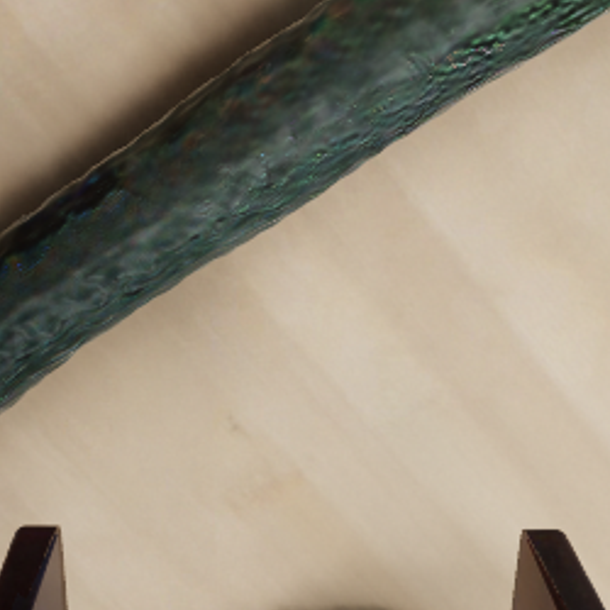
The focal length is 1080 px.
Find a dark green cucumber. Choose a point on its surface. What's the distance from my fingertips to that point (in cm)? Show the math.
Where the fingertips would meet: at (294, 549), depth: about 18.9 cm
Dark green cucumber: at (311, 76), depth: about 23.5 cm
Forward = object depth - fingertip depth = 23.5 - 18.9 = 4.6 cm
Right of the fingertips: about 0.5 cm
Down from the fingertips: about -9.7 cm
Distance = sqrt(forward^2 + right^2 + down^2) = sqrt(4.6^2 + 0.5^2 + (-9.7)^2) = 10.7 cm
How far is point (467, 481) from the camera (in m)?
0.316
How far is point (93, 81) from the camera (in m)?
0.266
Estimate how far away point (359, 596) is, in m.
0.330
